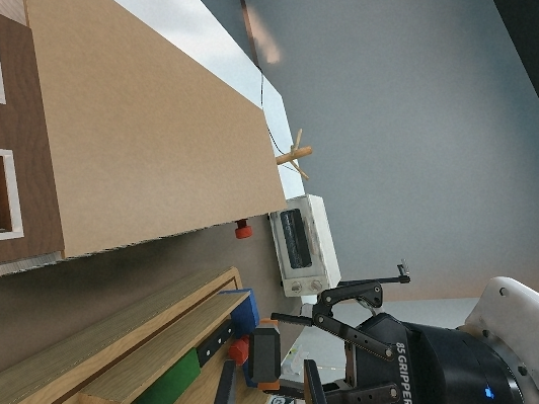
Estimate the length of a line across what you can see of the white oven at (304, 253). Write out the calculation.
Physical size ≈ 35.9 cm
Edges: (291, 198), (314, 294)
Apparent size = sqrt((314 - 291)^2 + (294 - 198)^2) = 99 px
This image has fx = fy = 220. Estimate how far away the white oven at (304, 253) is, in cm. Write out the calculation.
Distance from the camera = focal length * physical size / apparent size = 220 * 35.9 / 99 = 79.8 cm
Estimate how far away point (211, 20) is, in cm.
90.7
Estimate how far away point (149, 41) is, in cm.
22.9
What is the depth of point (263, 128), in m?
0.460
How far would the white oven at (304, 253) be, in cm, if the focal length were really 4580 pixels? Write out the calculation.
Distance from the camera = focal length * physical size / apparent size = 4580 * 35.9 / 99 = 1660.8 cm
